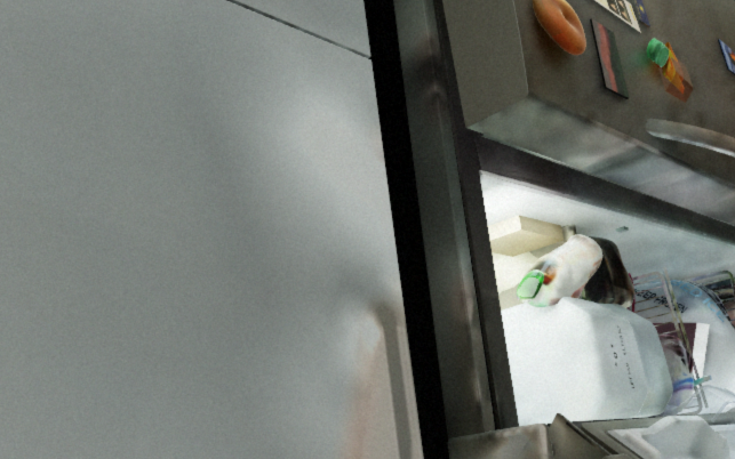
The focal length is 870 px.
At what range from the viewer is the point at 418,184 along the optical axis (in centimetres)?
105.9

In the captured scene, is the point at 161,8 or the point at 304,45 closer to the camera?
the point at 161,8

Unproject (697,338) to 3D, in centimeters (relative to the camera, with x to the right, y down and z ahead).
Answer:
(62.8, 20.7, 163.6)

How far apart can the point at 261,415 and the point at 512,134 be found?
480 millimetres

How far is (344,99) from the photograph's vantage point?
96.7 cm

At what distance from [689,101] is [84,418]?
1034 mm

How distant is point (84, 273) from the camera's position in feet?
2.24

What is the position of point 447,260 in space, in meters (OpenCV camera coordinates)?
(0.093, 0.036, 1.010)

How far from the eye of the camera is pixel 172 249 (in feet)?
2.45

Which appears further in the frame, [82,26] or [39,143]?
[82,26]

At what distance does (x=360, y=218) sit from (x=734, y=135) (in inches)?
32.34

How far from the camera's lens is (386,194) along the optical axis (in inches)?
38.18

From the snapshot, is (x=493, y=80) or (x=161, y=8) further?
(x=493, y=80)

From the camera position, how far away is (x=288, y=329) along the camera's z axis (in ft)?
2.66

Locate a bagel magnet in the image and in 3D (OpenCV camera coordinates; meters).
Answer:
[561, 26], at (0.228, -0.238, 1.000)

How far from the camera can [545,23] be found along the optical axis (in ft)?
3.29

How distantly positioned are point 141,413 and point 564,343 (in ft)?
2.31

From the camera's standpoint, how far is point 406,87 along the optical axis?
1100 millimetres
